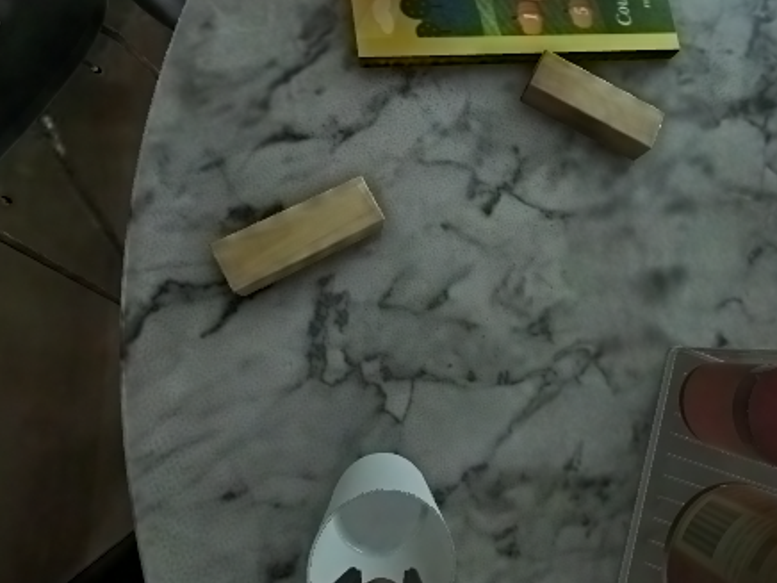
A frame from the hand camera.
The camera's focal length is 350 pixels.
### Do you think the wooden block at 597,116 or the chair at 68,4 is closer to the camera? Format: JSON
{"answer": "wooden block"}

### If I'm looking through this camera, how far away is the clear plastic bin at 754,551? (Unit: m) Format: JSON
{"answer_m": 0.123}

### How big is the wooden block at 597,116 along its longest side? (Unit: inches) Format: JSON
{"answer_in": 3.0}

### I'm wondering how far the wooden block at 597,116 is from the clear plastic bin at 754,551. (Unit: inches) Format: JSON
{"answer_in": 7.8}

